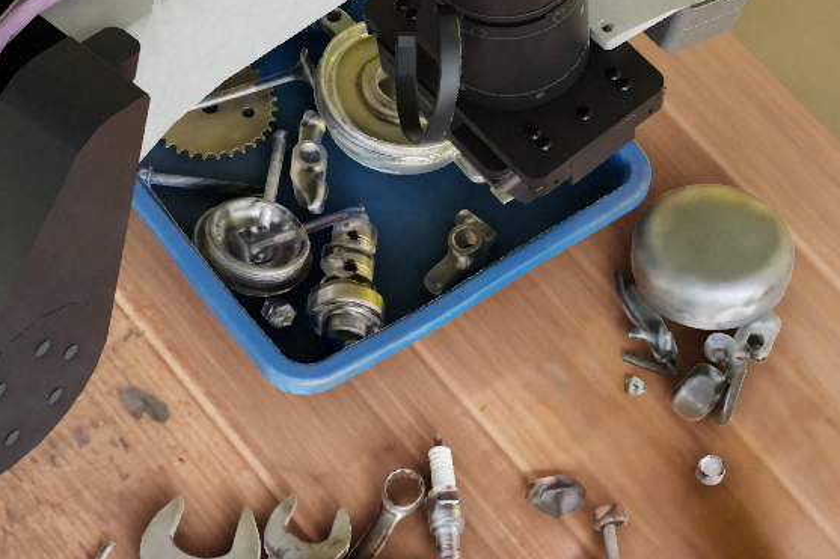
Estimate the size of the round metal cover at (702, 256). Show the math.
Actual span ≈ 6.6 cm
Edge pixels: (630, 256), (794, 256)
Apparent span = 794 - 630 = 164 px
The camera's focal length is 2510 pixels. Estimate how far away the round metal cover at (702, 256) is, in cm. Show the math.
Distance = focal length × actual span / apparent span = 2510 × 6.6 / 164 = 101.0 cm
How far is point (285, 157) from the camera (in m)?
1.056
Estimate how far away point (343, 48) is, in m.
1.064
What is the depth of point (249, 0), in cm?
67.1
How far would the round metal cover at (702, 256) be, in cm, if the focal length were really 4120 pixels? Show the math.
Distance = focal length × actual span / apparent span = 4120 × 6.6 / 164 = 165.8 cm
